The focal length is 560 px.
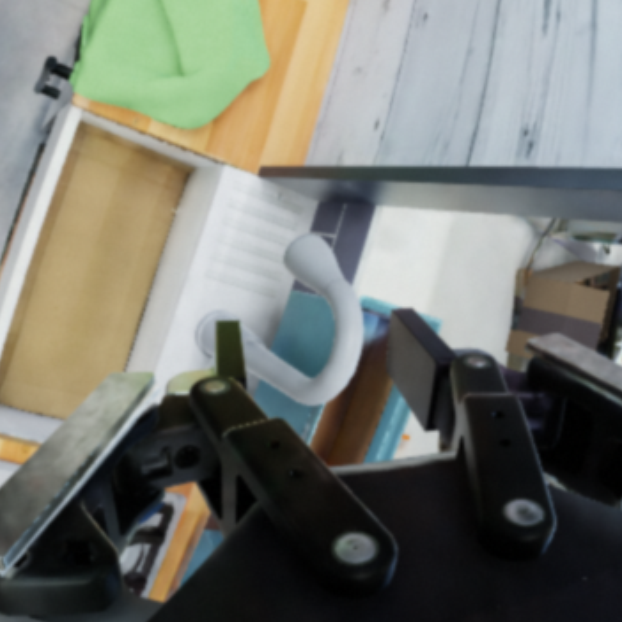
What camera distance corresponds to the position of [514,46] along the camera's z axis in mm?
365

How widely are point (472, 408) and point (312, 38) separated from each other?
0.540 metres

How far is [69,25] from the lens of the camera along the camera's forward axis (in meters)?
0.887

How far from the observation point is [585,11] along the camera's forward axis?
31.1 cm

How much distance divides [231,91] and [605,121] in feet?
1.139

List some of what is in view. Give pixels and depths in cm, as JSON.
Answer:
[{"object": "grey faucet", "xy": [318, 273], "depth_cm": 41.0}, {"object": "green cloth", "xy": [181, 46], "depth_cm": 46.7}]

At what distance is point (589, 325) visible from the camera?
151.5cm

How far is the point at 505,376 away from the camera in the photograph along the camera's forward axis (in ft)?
0.442

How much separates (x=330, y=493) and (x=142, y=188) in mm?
555

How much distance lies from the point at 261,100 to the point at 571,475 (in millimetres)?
494

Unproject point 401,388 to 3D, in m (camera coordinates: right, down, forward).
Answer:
(0.027, 0.023, 0.164)

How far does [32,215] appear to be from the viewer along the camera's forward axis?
1.483 feet

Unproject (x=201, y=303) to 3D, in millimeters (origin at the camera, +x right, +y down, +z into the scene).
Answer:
(-108, -6, 546)

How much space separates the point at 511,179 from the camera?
310 mm

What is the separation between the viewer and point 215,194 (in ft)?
1.736
